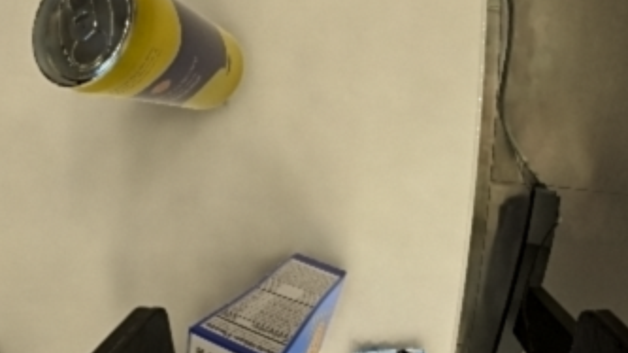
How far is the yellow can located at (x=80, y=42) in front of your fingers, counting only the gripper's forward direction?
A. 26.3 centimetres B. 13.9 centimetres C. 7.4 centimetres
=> C
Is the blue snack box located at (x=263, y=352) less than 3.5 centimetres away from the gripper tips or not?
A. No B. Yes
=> A
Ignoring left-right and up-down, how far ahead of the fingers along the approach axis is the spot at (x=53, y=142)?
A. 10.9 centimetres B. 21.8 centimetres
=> B
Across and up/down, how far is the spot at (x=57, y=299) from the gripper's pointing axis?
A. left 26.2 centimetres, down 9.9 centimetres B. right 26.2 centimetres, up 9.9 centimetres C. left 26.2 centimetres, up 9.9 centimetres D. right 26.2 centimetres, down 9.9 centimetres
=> A
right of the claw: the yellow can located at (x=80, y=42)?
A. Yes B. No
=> B
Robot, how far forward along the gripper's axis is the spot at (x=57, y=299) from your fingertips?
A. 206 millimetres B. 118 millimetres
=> A
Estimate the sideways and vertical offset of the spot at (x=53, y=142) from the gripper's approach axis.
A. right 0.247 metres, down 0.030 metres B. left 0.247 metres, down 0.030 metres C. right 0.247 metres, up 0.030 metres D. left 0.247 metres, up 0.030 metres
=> D
